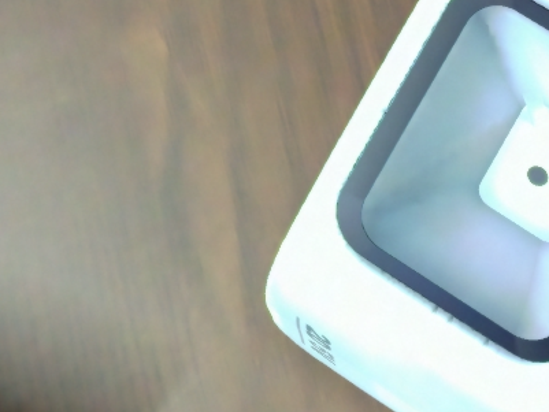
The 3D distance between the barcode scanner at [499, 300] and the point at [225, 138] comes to 11.4 centimeters.
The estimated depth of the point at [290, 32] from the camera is 94.9 centimeters.
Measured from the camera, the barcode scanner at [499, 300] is 86.8 centimeters away.
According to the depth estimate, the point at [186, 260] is 94.0 centimeters from the camera.
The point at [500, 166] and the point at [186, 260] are 10.1 centimeters apart.
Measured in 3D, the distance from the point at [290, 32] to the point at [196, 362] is 9.7 centimeters.
